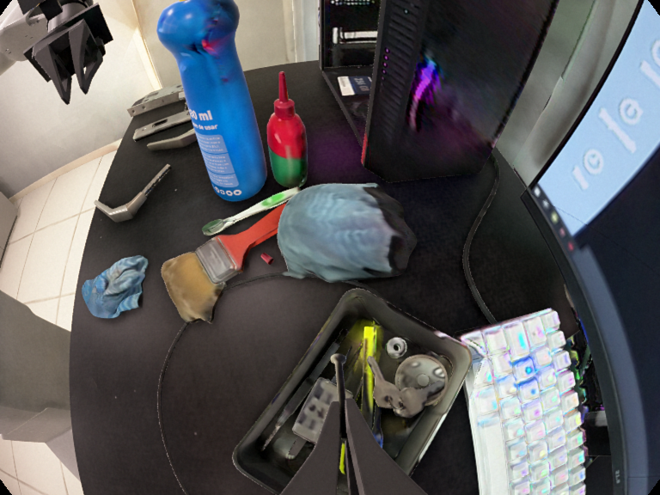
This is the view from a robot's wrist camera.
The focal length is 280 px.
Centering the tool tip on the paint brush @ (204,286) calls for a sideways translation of 11.8 cm left.
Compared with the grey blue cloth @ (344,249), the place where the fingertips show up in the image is lower.
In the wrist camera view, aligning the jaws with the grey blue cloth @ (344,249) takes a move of 0.7 cm right and 2.2 cm up.
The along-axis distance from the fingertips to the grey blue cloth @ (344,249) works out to 14.2 cm.
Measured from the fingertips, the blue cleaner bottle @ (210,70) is 23.1 cm away.
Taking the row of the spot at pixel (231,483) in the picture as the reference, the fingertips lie above it.
